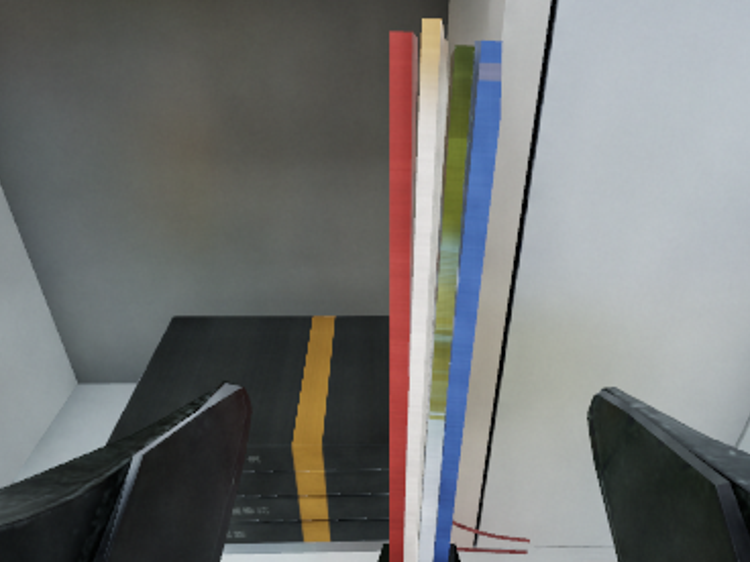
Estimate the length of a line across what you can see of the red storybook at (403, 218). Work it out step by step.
True size ~ 15.4 cm
Edges: (403, 33), (403, 535)
Apparent size = 535 - 33 = 502 px
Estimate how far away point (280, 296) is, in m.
0.56
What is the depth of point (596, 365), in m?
0.35
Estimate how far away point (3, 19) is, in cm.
41.9
